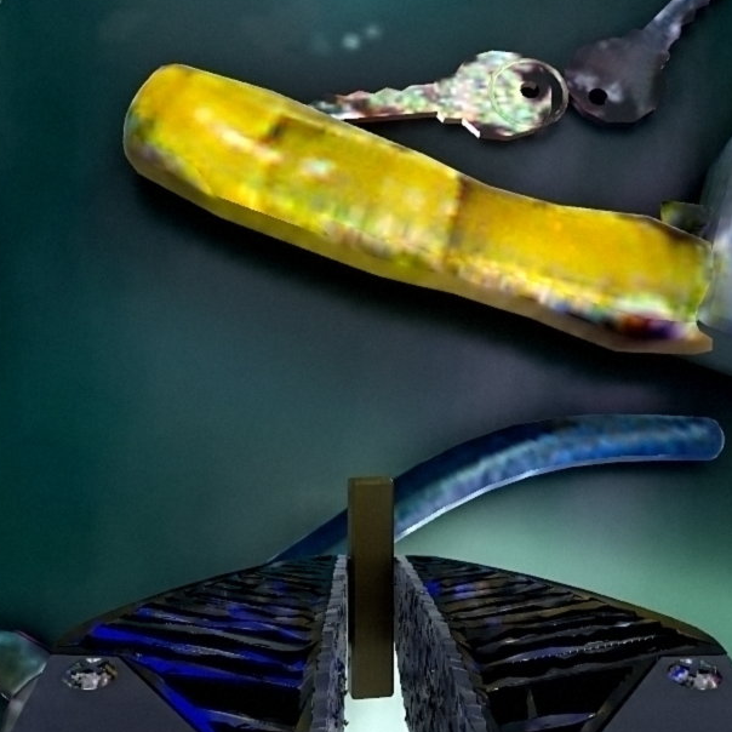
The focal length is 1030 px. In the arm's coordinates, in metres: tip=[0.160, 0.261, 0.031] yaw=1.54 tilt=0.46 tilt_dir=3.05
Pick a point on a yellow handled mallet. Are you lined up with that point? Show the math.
Yellow handled mallet: at (356, 211)
Going straight down, the gripper lands at: (352, 610)
Offset right in the image ≈ 0.000 m
Offset up in the image ≈ 0.072 m
Image right, in the arm's axes = (cos(yaw), sin(yaw)) = (cos(1.54), sin(1.54)) = (0.031, 1.000)
Image up, in the arm's axes = (-sin(yaw), cos(yaw)) = (-1.000, 0.031)
Move = offset right × image right + offset up × image up = 0.000 × (0.031, 1.000) + 0.072 × (-1.000, 0.031) = (-0.072, 0.002) m
Goal = tip + move = (0.160, 0.261) + (-0.072, 0.002) = (0.088, 0.263) m
Distance to move = √((-0.072)² + 0.002²) = 0.072 m
Lined up (within 0.02 m)? 0.072 ≥ 0.02, so no
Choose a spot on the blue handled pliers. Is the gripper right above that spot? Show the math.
Blue handled pliers: at (681, 435)
Going straight down, the gripper lands at: (352, 610)
Offset right in the image ≈ 0.062 m
Offset up in the image ≈ 0.031 m
Image right, in the arm's axes = (cos(yaw), sin(yaw)) = (cos(1.54), sin(1.54)) = (0.031, 1.000)
Image up, in the arm's axes = (-sin(yaw), cos(yaw)) = (-1.000, 0.031)
Move = offset right × image right + offset up × image up = 0.062 × (0.031, 1.000) + 0.031 × (-1.000, 0.031) = (-0.029, 0.063) m
Goal = tip + move = (0.160, 0.261) + (-0.029, 0.063) = (0.131, 0.324) m
Distance to move = √((-0.029)² + 0.063²) = 0.069 m
Lined up (within 0.02 m)? 0.069 ≥ 0.02, so no
